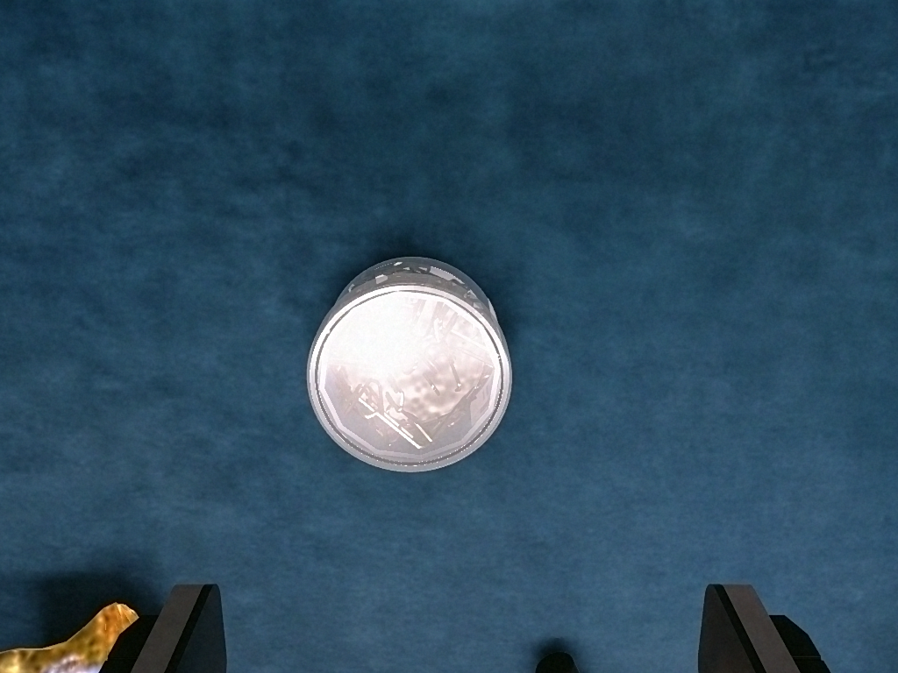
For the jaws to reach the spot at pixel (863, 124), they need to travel 12.0 cm right, 7.5 cm up and 12.9 cm forward.
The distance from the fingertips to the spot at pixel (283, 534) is 15.3 cm.
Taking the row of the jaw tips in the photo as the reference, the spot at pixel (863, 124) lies above it.
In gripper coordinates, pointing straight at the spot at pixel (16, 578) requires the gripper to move down.
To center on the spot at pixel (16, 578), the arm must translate left.
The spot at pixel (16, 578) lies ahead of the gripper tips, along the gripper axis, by 12.5 cm.
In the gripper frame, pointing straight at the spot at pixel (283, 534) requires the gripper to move down.
